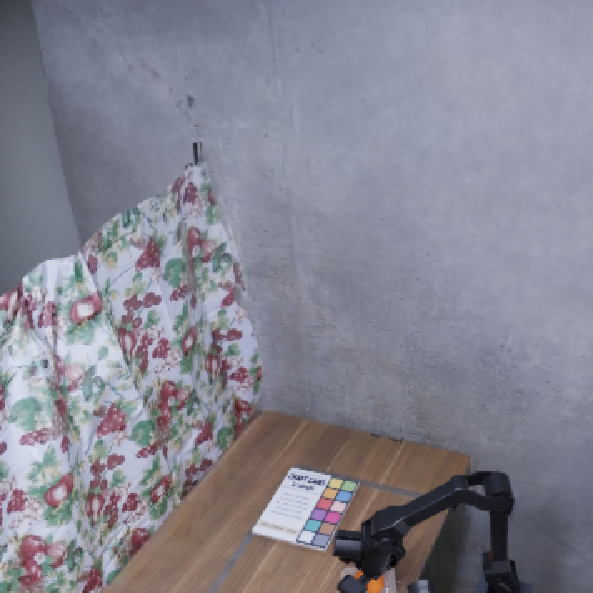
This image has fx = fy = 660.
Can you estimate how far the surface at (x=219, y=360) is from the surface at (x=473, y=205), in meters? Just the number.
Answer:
0.90
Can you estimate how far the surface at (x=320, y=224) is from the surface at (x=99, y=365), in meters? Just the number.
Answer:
0.72
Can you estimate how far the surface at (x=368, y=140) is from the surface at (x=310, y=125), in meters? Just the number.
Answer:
0.17
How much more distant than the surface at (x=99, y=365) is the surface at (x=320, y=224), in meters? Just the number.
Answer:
0.32
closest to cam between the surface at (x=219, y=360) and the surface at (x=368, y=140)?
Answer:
surface at (x=368, y=140)
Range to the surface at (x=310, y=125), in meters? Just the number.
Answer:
1.70
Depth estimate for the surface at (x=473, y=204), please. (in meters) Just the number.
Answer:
1.58
